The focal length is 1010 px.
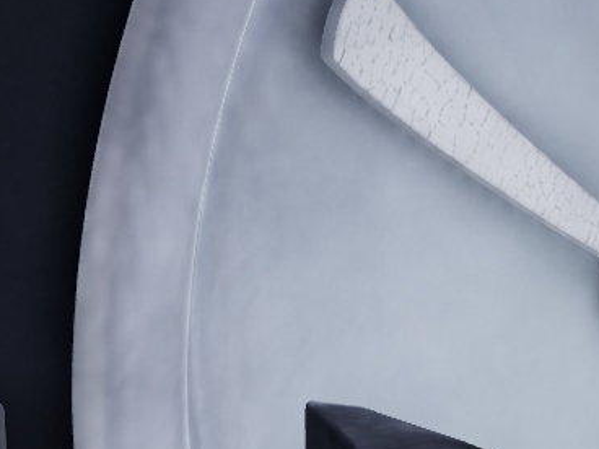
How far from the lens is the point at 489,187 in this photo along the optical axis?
0.195 metres

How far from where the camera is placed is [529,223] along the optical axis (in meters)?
0.216

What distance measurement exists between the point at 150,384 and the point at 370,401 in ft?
0.233

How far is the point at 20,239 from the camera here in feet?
0.418

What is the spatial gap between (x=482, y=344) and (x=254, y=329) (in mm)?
68

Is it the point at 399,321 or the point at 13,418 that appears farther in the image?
the point at 399,321

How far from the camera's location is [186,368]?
0.134 meters

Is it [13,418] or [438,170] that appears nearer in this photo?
[13,418]

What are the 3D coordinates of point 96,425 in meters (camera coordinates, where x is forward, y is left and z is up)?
(0.120, 0.024, -0.024)

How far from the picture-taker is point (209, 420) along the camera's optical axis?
0.156m

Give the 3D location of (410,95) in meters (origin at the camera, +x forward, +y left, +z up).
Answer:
(0.170, -0.018, 0.022)

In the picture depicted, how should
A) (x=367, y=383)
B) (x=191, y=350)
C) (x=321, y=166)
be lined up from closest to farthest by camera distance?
(x=191, y=350) < (x=321, y=166) < (x=367, y=383)

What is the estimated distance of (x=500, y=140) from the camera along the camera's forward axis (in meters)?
0.191

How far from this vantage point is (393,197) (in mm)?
181

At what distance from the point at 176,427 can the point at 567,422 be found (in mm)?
140

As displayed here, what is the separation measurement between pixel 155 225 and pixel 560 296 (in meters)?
0.136

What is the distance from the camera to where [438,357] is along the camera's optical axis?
0.201 meters
